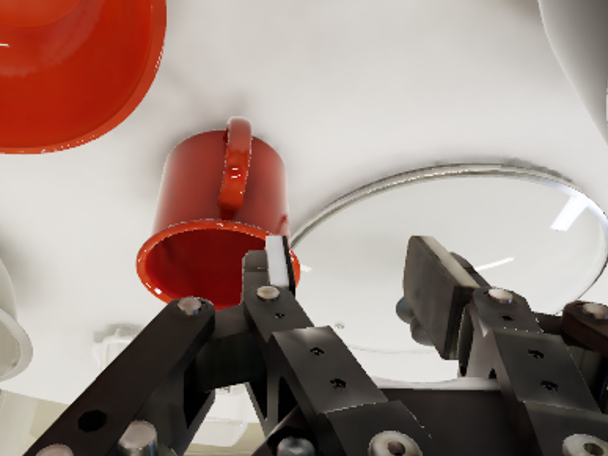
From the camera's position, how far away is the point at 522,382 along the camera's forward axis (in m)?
0.092

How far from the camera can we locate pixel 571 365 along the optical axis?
0.098 m

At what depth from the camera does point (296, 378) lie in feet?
0.292

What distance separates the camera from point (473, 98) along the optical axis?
1.009 feet

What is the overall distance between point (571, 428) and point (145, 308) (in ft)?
1.417

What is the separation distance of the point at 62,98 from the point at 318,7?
0.443ft

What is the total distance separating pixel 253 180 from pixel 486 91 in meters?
0.137

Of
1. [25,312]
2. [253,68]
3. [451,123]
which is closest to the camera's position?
[253,68]

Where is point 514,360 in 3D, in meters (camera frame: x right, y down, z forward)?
(0.036, 0.023, 0.098)

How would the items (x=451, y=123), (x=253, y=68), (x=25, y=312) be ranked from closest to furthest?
1. (x=253, y=68)
2. (x=451, y=123)
3. (x=25, y=312)

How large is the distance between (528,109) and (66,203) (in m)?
0.301

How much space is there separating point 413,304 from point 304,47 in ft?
0.534

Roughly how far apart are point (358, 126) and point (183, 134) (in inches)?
4.16

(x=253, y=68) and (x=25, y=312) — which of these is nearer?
(x=253, y=68)

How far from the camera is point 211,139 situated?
0.986 ft

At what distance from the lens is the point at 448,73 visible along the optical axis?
29.3cm

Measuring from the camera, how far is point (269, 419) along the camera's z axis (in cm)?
10.8

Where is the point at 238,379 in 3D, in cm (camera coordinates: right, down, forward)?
(-1.6, 3.5, 12.0)

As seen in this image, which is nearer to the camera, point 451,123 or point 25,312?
point 451,123

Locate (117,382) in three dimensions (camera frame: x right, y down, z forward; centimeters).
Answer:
(-3.4, 2.8, 9.0)

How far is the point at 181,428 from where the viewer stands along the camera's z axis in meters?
0.106

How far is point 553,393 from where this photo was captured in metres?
0.090
